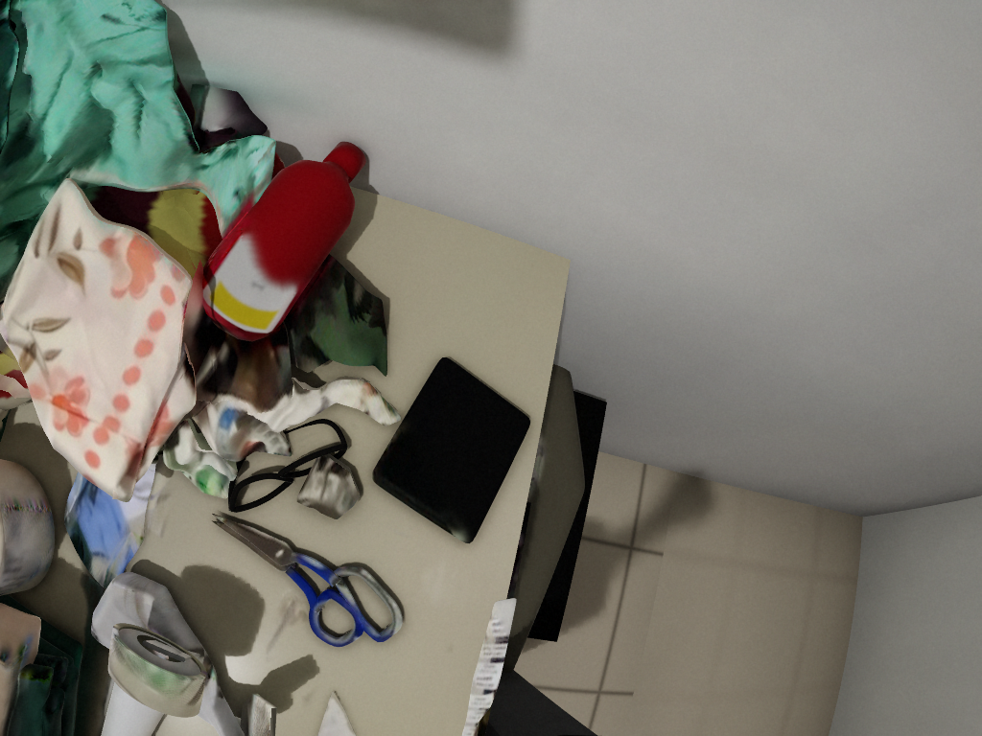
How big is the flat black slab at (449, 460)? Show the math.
Actual size ≈ 14.0 cm
Opposite edges: (418, 513), (492, 390)
Apparent size = √((492 - 418)² + (513 - 390)²) = 144 px
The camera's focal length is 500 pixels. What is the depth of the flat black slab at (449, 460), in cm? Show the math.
Depth = focal length · actual size / apparent size = 500 · 14.0 / 144 = 48.6 cm
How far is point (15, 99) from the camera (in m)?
0.21
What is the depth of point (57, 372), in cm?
29.0
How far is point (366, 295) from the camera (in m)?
0.46
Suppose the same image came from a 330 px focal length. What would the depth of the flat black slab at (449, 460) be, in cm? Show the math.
Depth = focal length · actual size / apparent size = 330 · 14.0 / 144 = 32.1 cm
